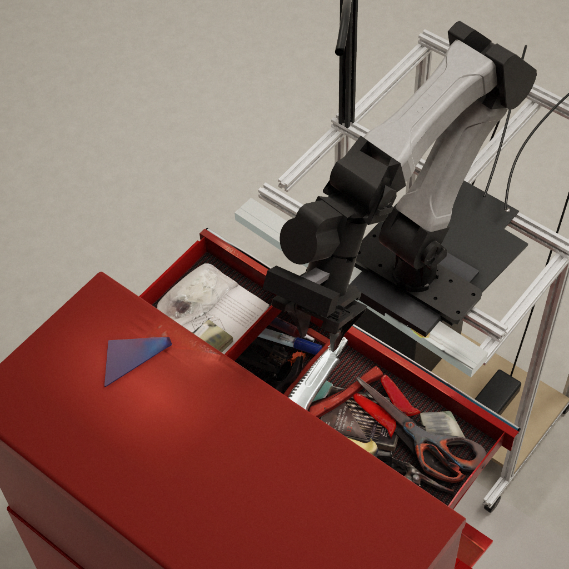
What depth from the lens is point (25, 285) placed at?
2.92 meters

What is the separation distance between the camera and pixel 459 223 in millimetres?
1866

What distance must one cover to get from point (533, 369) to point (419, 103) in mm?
824

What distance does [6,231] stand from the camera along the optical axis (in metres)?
3.02

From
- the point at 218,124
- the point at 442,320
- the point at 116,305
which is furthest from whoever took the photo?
the point at 218,124

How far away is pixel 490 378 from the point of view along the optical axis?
2626 millimetres

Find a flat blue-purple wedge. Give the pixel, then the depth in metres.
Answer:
[124,358], 1.533 metres

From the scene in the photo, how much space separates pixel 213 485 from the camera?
1.43 m

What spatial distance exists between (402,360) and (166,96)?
179.7cm

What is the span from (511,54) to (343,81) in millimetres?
488

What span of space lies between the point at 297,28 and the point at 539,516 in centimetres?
159.7

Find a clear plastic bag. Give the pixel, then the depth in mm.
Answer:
[208, 290], 1717 mm

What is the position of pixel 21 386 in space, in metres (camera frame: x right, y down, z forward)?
(-0.334, 0.129, 1.516)

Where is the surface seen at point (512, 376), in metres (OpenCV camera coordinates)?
(0.501, 0.202, 2.627)

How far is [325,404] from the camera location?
1.64 meters

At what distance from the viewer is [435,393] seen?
5.416 ft

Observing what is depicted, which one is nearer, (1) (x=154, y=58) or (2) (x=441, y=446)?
(2) (x=441, y=446)

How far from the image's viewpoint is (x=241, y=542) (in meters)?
1.39

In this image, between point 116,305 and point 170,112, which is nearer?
point 116,305
